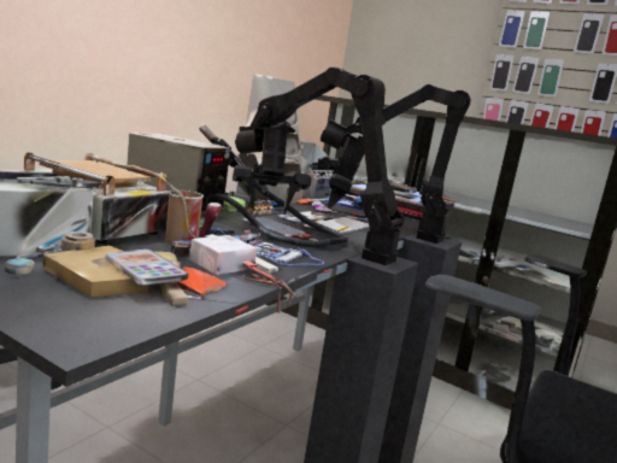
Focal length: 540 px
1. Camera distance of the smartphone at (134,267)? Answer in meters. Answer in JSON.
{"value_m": 0.85}
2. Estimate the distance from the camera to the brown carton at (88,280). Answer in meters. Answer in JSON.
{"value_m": 0.80}
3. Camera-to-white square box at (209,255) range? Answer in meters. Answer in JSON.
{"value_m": 0.99}
